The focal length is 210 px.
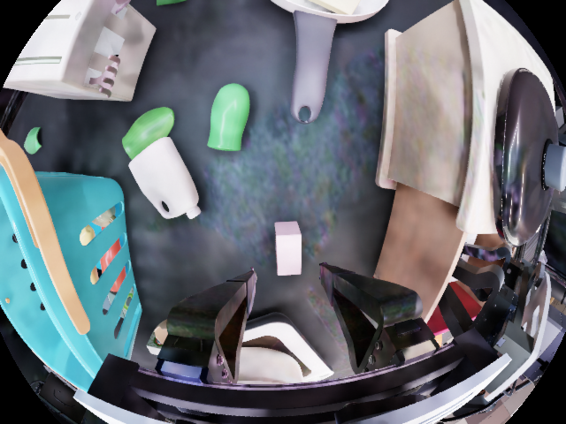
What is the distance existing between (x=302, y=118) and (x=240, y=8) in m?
0.120

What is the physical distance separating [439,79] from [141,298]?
1.156 feet

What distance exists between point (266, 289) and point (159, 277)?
0.388ft

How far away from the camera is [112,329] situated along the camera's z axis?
119 millimetres

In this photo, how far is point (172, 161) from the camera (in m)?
0.140

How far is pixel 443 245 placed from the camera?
109 millimetres

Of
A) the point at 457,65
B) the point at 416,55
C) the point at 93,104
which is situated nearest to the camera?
the point at 457,65

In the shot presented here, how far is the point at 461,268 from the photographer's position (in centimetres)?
10.3

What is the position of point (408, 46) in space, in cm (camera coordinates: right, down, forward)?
(10.1, -13.4, 11.2)

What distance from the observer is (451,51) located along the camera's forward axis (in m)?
0.072

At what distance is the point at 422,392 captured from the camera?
5.2cm

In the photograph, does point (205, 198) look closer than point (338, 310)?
No

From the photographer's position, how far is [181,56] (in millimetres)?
131

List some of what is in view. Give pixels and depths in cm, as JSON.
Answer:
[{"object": "black toy pot lid", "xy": [517, 200], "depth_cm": 5.7}, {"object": "white plastic container", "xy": [157, 169], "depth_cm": 13.6}, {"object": "small white block", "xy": [288, 241], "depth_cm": 15.8}]

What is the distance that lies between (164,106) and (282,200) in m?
0.132

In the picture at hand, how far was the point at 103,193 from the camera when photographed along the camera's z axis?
12.3 centimetres

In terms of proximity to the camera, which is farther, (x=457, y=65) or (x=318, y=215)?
(x=318, y=215)

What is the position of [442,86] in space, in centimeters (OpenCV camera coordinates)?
(10.0, -7.9, 8.9)
